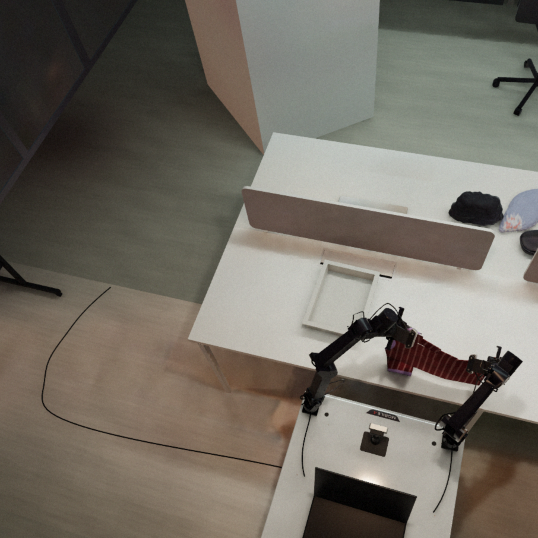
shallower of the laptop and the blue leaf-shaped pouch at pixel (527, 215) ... The laptop.
